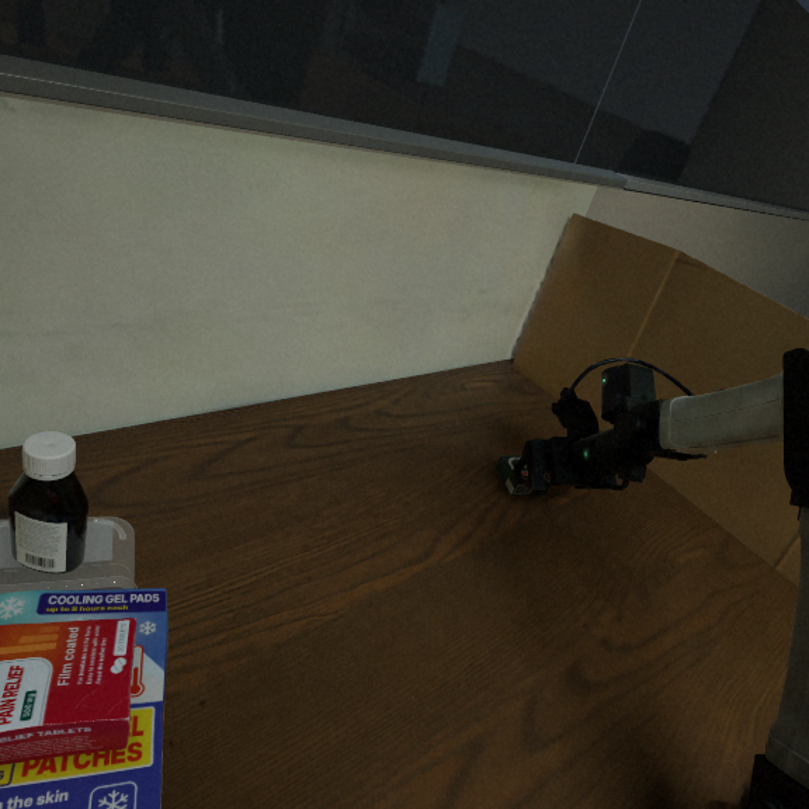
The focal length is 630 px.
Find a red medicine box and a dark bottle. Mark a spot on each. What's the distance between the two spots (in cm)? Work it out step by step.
Red medicine box: at (4, 679), depth ≈ 34.4 cm
Dark bottle: at (40, 510), depth ≈ 43.2 cm
Offset in the image plane ≈ 8.8 cm
Depth offset = 43.2 - 34.4 = 8.8 cm
Straight-line distance = √(offset in the image plane² + depth offset²) = √(8.8² + 8.8²) = 12.4 cm
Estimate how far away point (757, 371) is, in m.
0.983
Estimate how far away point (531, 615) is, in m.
0.739
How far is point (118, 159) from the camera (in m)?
0.589
